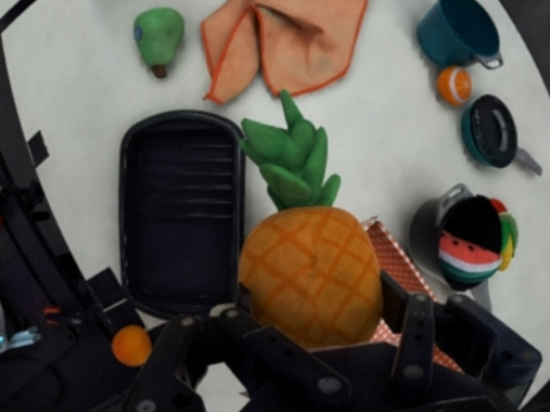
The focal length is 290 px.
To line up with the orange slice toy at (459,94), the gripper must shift right.
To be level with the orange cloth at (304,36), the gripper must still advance 21.6 centimeters.
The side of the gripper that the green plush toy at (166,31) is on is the left.
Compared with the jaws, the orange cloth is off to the right.
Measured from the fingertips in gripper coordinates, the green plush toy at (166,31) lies 14.1 centimeters to the left, 23.1 centimeters up and 18.2 centimeters forward.
